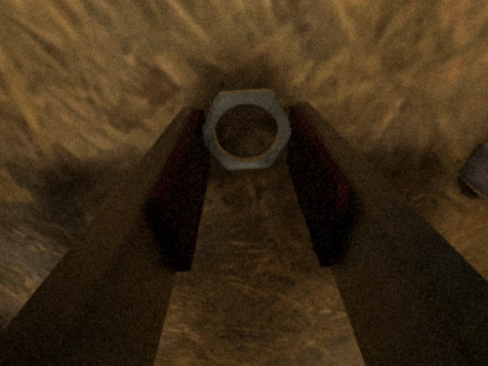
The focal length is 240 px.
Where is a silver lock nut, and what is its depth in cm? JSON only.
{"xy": [256, 95], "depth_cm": 6.6}
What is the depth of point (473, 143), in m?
0.104
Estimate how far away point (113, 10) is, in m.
0.076
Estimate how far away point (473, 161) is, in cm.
10.5
